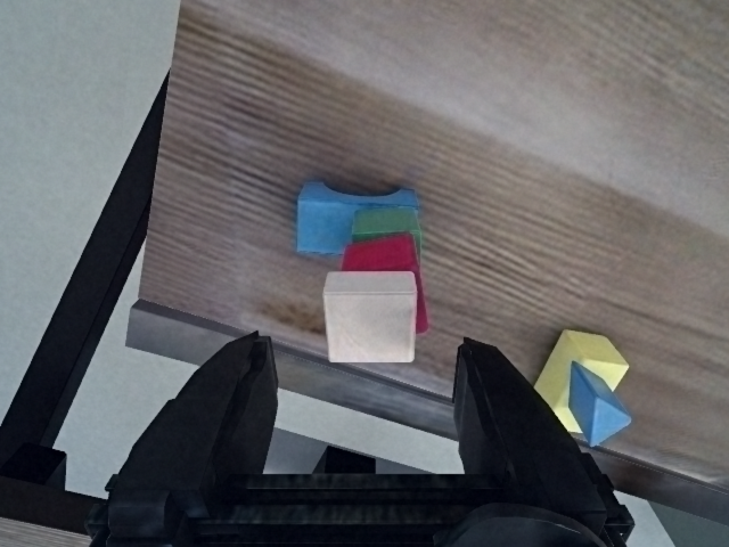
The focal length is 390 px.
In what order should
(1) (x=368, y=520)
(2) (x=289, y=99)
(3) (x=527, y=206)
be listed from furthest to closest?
(3) (x=527, y=206), (2) (x=289, y=99), (1) (x=368, y=520)

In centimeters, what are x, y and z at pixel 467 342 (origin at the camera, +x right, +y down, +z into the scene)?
(2.9, 1.9, 11.1)

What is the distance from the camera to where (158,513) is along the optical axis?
0.066 metres

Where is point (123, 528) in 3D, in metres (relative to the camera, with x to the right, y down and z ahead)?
(-0.040, 0.043, 0.066)

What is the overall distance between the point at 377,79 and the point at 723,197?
0.197 meters

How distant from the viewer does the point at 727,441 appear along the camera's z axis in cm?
30.2

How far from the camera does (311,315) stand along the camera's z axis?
0.840ft

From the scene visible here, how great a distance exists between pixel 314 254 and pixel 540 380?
17.7 centimetres

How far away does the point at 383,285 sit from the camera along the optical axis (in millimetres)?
128

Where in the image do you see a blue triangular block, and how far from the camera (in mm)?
[595,407], 207 mm

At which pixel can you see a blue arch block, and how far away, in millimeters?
(316, 223), 194 millimeters

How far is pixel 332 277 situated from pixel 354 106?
4.12 inches

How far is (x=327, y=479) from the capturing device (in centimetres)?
7.9

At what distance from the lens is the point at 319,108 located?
196 millimetres

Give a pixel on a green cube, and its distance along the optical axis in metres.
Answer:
(377,218), 0.177 metres

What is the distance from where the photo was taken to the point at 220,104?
0.645 feet

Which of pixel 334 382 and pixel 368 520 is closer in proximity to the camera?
pixel 368 520

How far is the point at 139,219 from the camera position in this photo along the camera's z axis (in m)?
0.216

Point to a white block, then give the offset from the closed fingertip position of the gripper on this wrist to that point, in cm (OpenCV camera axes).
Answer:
[353,325], offset (-0.4, -0.9, 1.5)

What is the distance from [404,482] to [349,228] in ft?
0.437

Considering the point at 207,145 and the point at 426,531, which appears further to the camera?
the point at 207,145
